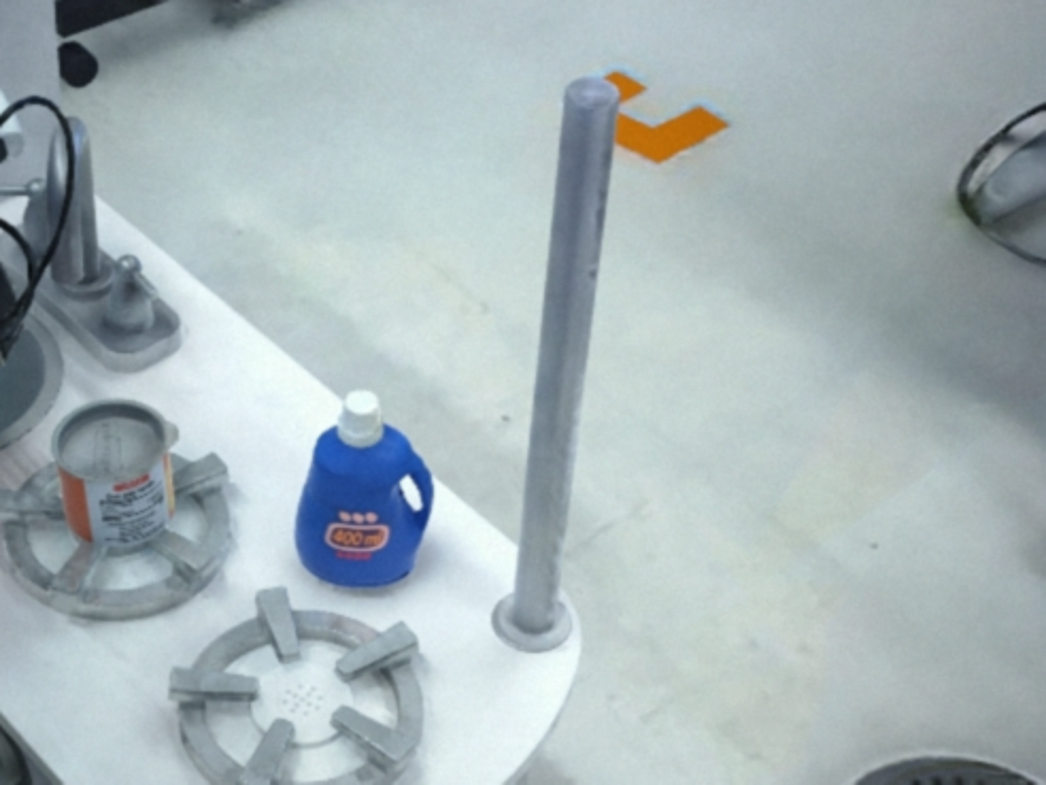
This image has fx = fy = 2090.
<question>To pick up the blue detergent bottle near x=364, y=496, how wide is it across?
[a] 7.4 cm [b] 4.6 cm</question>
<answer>[a]</answer>
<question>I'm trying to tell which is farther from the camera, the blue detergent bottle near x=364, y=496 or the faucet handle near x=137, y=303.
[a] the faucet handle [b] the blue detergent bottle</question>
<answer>[a]</answer>
